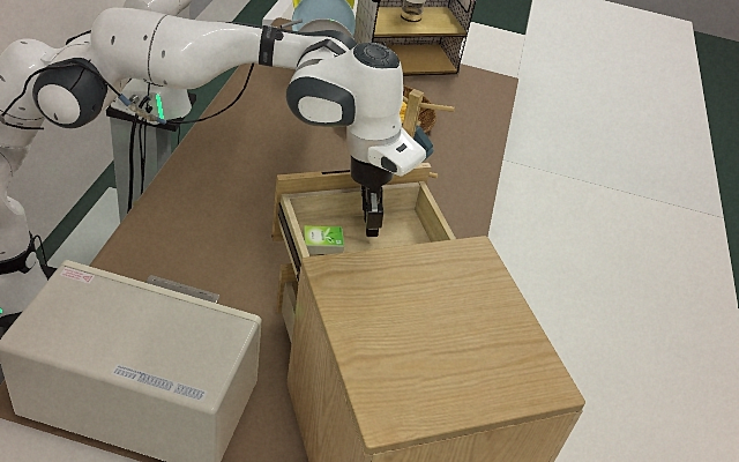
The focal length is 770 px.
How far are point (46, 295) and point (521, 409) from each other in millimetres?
774

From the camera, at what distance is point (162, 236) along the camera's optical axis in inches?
66.06

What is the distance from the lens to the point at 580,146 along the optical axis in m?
2.18

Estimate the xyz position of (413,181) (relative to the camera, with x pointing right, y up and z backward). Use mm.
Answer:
(87, 96, -1505)

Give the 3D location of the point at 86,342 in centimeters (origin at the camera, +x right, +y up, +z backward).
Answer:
(-44.1, -17.3, -120.3)

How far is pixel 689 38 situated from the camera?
9.175 ft

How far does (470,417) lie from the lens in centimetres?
104.6

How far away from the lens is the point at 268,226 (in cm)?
174.8

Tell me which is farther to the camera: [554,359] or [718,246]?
[718,246]

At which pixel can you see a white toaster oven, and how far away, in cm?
(111, 347), 120.3 cm

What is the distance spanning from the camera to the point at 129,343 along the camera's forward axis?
3.980 feet

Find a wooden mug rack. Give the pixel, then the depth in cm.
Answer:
[415,101], 162.8 cm

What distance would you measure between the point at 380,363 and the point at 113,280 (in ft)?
1.66

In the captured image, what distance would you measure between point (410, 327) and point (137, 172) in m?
1.46

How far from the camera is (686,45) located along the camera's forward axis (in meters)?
2.75

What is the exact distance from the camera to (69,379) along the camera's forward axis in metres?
1.18

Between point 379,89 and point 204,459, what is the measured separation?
2.117 ft

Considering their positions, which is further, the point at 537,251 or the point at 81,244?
the point at 81,244

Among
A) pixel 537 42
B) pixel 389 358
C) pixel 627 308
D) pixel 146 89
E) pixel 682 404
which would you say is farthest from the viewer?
pixel 537 42
